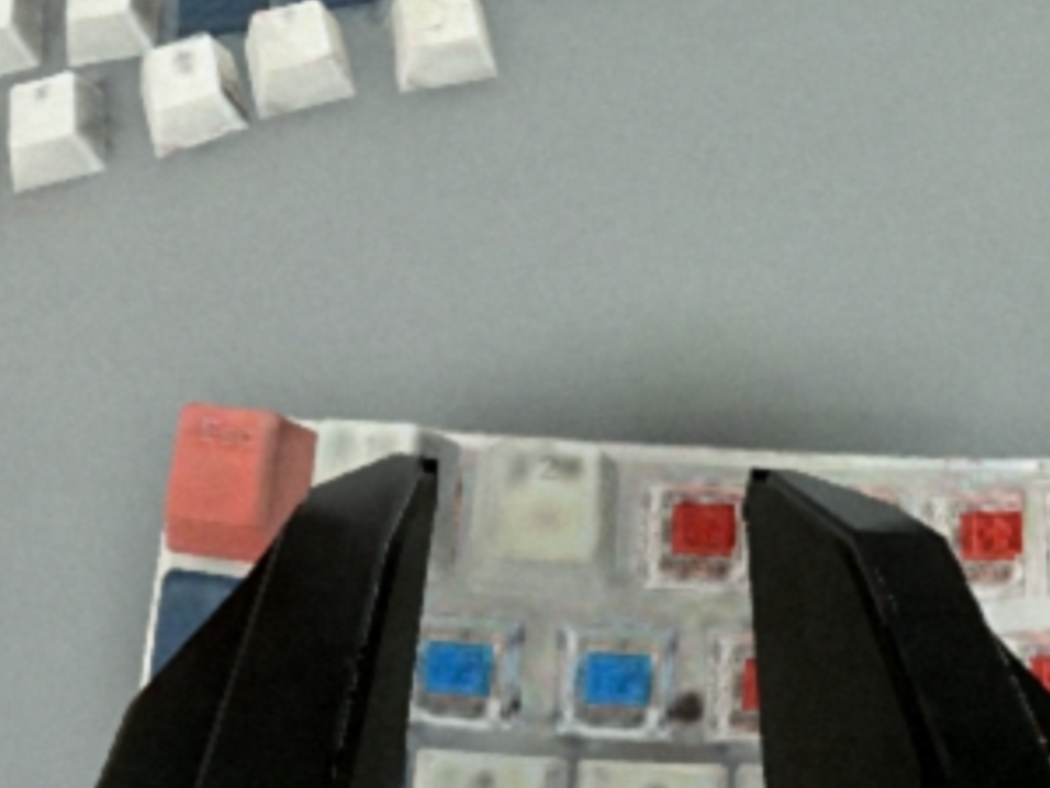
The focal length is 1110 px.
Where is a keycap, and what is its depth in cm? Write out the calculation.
Location: (572, 495)
Edge pixels: (472, 514), (615, 524)
Apparent size = √((615 - 472)² + (524 - 514)²) = 143 px
Physical size ≈ 1.7 cm
Depth = focal length × physical size / apparent size = 1110 × 1.7 / 143 = 13.2 cm
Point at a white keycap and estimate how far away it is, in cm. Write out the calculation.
Location: (204, 85)
Edge pixels: (143, 107), (237, 76)
Apparent size = √((237 - 143)² + (107 - 76)²) = 99 px
Physical size ≈ 1.8 cm
Depth = focal length × physical size / apparent size = 1110 × 1.8 / 99 = 20.2 cm
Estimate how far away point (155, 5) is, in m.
0.205
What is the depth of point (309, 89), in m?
0.193
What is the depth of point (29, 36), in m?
0.198
